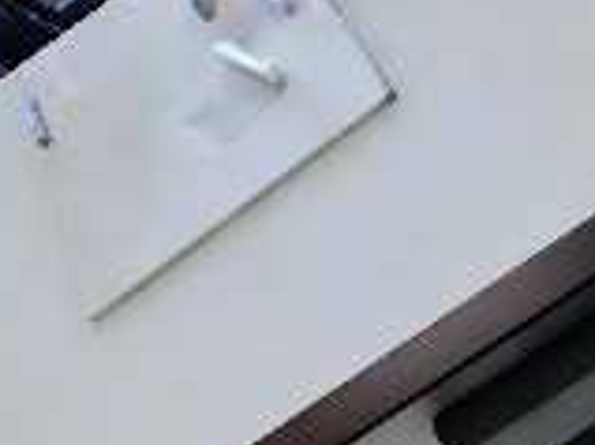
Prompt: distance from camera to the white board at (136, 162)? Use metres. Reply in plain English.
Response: Relative to the camera, the white board at (136, 162) sits at a depth of 0.867m.

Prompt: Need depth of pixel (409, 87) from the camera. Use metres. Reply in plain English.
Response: The photo places pixel (409, 87) at a depth of 0.773m.

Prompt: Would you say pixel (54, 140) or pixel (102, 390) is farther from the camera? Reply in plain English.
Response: Depth comparison of pixel (54, 140) and pixel (102, 390): the farther is pixel (54, 140).

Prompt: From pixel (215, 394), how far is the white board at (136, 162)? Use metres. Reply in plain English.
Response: Going straight from pixel (215, 394) to the white board at (136, 162) covers 0.205m.

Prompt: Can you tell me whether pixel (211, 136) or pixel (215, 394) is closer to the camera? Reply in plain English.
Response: Checking pixel (211, 136) against pixel (215, 394), the one with less depth is pixel (215, 394).

